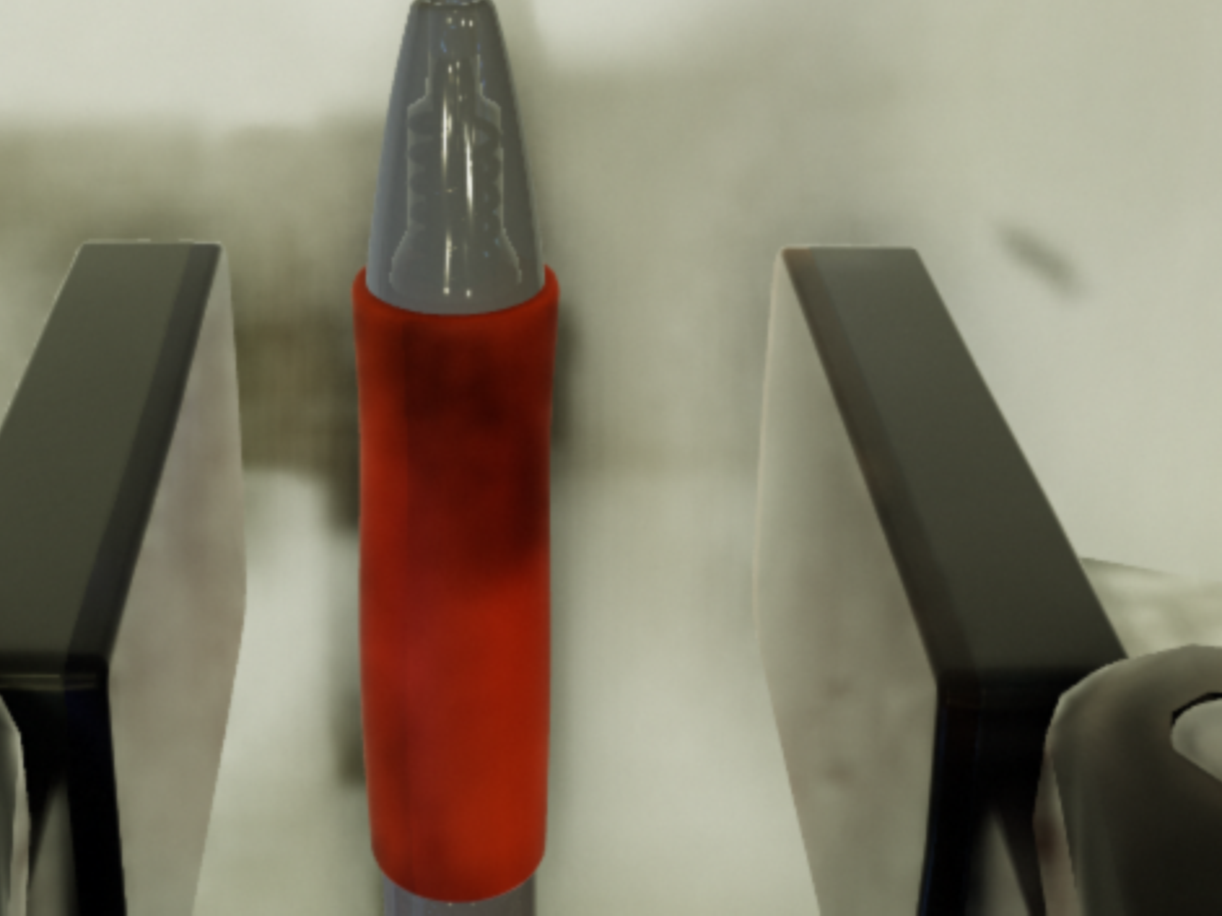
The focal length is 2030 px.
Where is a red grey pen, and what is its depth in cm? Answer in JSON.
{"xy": [439, 836], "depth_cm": 12.0}
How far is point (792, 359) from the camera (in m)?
0.09
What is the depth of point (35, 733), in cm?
6.6
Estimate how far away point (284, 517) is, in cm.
12.4
